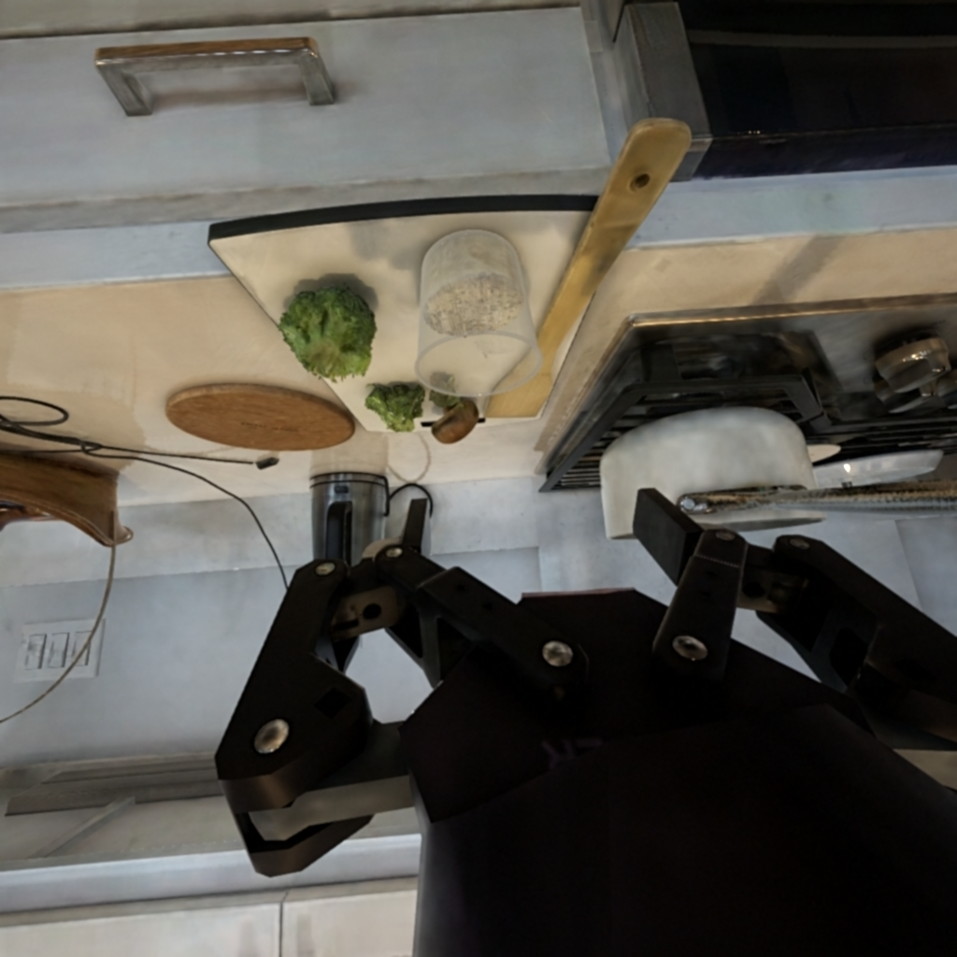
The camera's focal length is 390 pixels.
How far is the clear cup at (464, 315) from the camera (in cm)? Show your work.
True span ≈ 5.8 cm
Opposite edges: (418, 327), (527, 300)
Span in the image = sqrt((527 - 418)^2 + (327 - 300)^2) = 112 px
Depth = focal length * true span / span in the image = 390 * 5.8 / 112 = 20.2 cm
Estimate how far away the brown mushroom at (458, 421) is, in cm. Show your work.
True span ≈ 5.2 cm
Opposite edges: (430, 431), (479, 414)
Span in the image = sqrt((479 - 430)^2 + (431 - 414)^2) = 52 px
Depth = focal length * true span / span in the image = 390 * 5.2 / 52 = 39.0 cm
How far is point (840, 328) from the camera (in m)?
0.32
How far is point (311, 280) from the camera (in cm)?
22.7
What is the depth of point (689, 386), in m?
0.32
